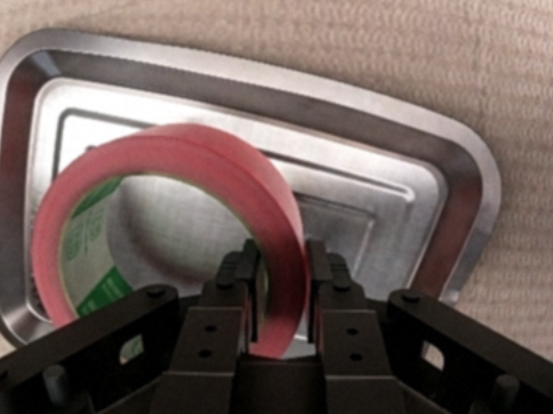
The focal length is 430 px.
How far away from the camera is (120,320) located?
0.096 meters

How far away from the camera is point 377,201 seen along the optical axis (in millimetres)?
203

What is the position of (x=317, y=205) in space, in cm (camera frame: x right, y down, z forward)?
(2.0, -0.1, 20.4)

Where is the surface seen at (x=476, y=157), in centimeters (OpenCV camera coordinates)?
(9.1, -2.4, 18.1)

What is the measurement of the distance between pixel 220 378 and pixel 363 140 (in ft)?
0.493

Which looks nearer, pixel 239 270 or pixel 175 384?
pixel 175 384

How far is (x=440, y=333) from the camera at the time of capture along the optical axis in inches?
3.59

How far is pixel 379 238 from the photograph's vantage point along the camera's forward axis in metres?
0.208

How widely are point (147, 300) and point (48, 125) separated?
0.138 m

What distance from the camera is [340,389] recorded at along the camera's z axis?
6.3 cm

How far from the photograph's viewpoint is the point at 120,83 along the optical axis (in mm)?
189

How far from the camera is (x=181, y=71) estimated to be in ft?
0.574

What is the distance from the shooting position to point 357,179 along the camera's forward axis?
0.656ft

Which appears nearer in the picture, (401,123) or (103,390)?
(103,390)

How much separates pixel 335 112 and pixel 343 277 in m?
0.081

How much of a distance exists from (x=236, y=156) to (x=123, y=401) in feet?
0.280

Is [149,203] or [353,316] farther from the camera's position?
[149,203]
